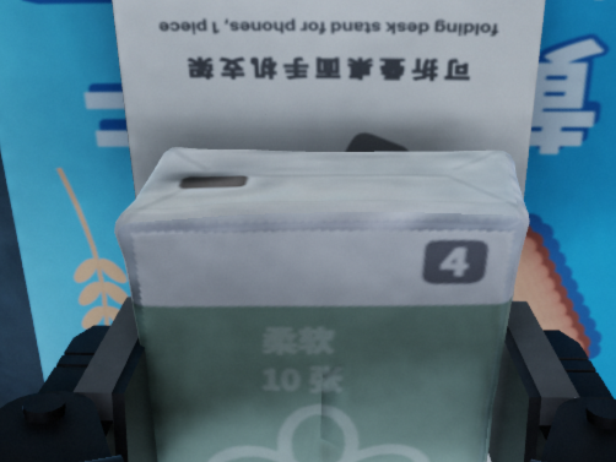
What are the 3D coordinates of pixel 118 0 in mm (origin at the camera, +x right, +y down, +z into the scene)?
(-30, -36, 147)

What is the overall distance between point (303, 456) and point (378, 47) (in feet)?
0.21

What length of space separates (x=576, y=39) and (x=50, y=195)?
0.359 feet

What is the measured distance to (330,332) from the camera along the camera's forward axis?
0.430 ft

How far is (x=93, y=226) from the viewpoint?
19.9 centimetres

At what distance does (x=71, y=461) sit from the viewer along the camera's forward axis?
0.339ft

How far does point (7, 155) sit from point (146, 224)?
80mm

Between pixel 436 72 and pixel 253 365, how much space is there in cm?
5.5

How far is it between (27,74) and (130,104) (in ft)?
0.13

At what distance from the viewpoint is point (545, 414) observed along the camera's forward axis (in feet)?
0.40

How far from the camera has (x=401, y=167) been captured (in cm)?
13.4

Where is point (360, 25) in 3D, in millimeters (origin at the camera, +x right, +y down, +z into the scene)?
(8, -32, 146)

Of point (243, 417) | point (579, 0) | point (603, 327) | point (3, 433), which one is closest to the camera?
point (3, 433)

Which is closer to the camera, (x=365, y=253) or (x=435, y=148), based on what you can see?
(x=365, y=253)

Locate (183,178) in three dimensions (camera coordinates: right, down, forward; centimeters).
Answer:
(-1.8, -0.7, 13.2)

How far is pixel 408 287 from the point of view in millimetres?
127

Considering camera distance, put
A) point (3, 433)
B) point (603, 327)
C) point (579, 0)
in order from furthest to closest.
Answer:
point (603, 327) → point (579, 0) → point (3, 433)

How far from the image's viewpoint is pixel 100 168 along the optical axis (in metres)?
0.19

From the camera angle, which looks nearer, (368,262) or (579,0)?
(368,262)

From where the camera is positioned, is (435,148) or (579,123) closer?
(435,148)

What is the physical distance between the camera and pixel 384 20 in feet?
0.48

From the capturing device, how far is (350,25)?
0.15m
